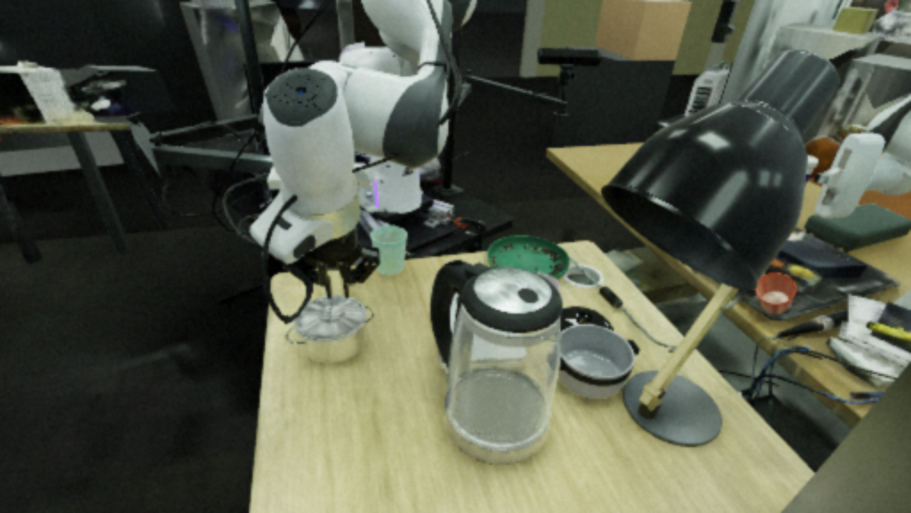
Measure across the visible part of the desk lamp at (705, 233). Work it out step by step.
Actual size ≈ 15.0 cm
Opposite edges: (603, 196), (773, 259)
Apparent size = √((773 - 603)² + (259 - 196)²) = 181 px
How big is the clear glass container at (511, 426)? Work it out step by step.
Actual size ≈ 27.1 cm
Opposite edges: (496, 267), (496, 464)
Apparent size = 464 - 267 = 197 px
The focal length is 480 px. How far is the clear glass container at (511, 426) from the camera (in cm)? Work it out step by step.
Distance = focal length × actual size / apparent size = 480 × 27.1 / 197 = 66.0 cm
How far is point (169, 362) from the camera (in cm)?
186.9
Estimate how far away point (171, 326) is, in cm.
203.8
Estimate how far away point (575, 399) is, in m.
0.763
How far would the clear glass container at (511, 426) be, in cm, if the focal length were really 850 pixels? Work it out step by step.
Distance = focal length × actual size / apparent size = 850 × 27.1 / 197 = 116.9 cm
